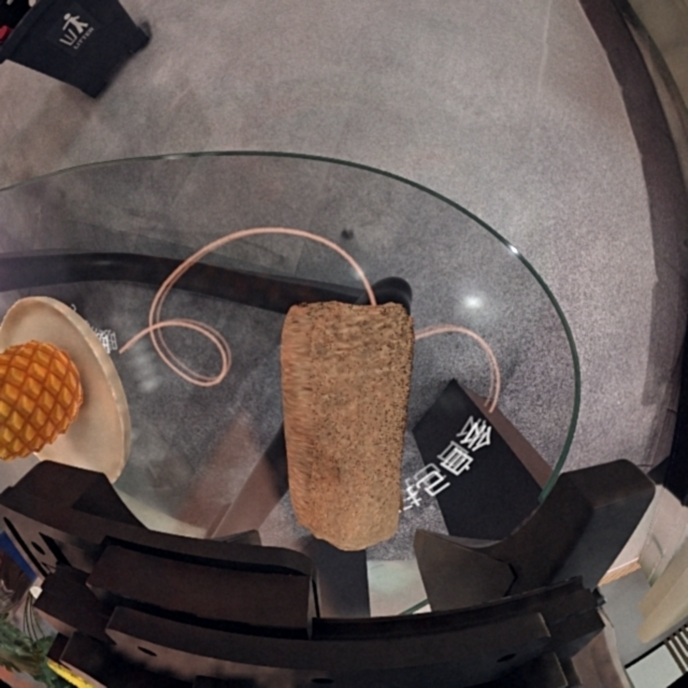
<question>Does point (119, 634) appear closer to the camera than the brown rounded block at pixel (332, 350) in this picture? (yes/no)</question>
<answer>yes</answer>
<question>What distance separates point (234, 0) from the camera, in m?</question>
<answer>approx. 0.438 metres</answer>
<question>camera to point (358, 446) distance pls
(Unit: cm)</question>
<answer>approx. 19.9 centimetres</answer>
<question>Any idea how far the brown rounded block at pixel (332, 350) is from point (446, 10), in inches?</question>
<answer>approx. 30.8 inches</answer>
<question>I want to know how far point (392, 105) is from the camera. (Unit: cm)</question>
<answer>approx. 51.8 centimetres</answer>
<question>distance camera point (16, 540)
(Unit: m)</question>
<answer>approx. 0.035 metres</answer>
